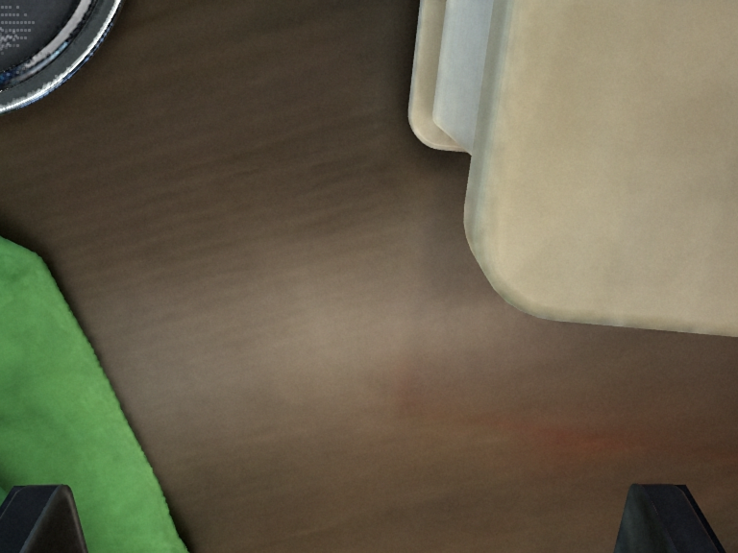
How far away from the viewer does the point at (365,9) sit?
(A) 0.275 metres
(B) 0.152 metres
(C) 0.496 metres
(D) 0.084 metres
(B) 0.152 metres
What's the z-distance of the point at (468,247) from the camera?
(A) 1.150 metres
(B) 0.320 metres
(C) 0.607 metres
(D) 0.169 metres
(D) 0.169 metres
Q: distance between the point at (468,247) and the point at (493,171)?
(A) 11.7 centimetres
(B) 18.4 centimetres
(A) 11.7 centimetres
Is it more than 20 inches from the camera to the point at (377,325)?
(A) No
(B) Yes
(A) No
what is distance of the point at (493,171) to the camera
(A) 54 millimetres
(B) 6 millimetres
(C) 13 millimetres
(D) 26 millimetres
(A) 54 millimetres
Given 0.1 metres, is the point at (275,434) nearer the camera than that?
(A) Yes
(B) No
(B) No
